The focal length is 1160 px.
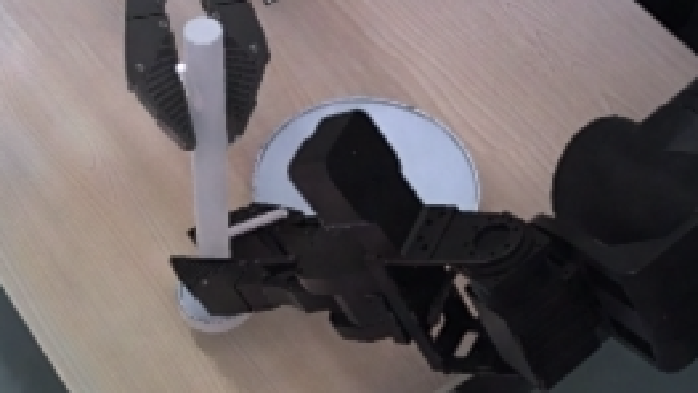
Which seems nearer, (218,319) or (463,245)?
(463,245)

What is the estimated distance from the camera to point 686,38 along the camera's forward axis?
146.4 centimetres

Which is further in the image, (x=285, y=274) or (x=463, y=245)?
(x=285, y=274)

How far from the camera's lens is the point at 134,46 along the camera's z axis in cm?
63.8

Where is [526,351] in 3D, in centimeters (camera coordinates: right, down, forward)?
(9.3, 8.1, 61.0)

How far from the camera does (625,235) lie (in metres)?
0.606

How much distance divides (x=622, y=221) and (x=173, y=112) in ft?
0.810

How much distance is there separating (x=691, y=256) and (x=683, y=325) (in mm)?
36

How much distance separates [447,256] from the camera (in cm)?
60.2

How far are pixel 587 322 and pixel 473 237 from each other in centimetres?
7.8

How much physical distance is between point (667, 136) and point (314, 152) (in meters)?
0.187

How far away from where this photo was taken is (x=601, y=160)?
63.1 cm

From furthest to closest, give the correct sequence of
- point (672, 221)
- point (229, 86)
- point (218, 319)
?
point (218, 319)
point (229, 86)
point (672, 221)

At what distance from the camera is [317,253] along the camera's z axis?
2.200 feet

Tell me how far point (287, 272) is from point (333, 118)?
0.446ft

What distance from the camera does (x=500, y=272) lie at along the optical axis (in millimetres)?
586

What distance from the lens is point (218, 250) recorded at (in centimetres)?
74.8

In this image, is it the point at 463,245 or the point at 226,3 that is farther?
the point at 226,3

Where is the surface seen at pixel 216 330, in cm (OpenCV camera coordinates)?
(-9.1, 9.2, 79.6)

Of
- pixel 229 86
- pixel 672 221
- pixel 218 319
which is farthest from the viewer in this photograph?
pixel 218 319

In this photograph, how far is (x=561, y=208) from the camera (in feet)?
2.144

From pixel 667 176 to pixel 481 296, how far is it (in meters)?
0.111

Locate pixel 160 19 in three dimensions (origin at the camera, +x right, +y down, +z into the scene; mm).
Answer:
(-104, -97, 643)
